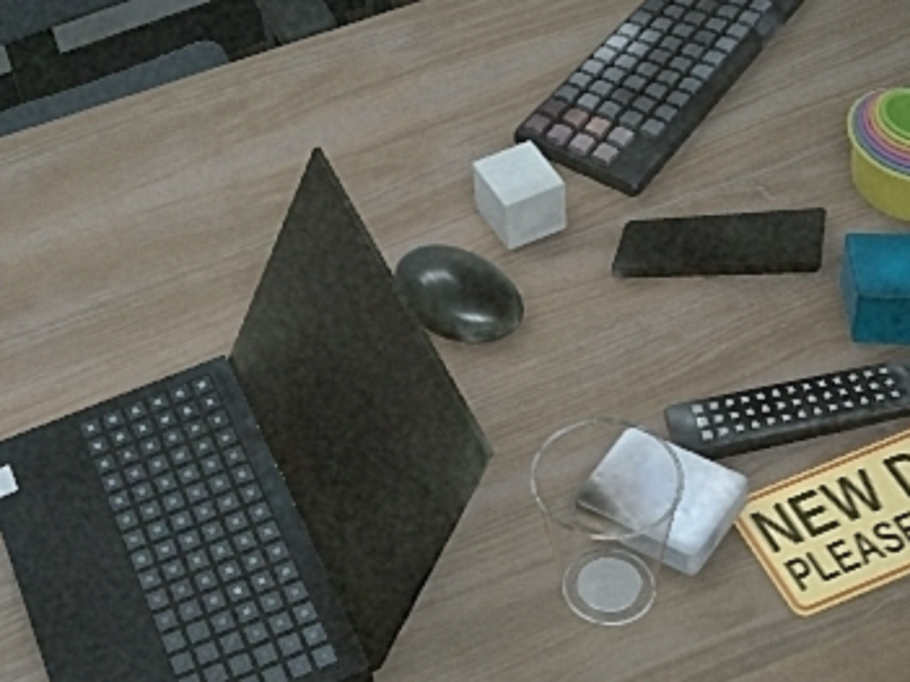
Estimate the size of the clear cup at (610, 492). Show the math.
Physical size ~ 13.3 cm
Edges: (588, 420), (646, 608)
Apparent size = sqrt((646 - 588)**2 + (608 - 420)**2) = 197 px
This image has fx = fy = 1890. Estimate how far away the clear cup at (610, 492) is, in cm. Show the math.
Depth = focal length * physical size / apparent size = 1890 * 13.3 / 197 = 127.6 cm
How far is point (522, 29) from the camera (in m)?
1.619
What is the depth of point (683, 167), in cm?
149.0
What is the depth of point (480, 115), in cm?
156.0
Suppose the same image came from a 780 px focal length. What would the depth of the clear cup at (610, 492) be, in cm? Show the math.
Depth = focal length * physical size / apparent size = 780 * 13.3 / 197 = 52.7 cm
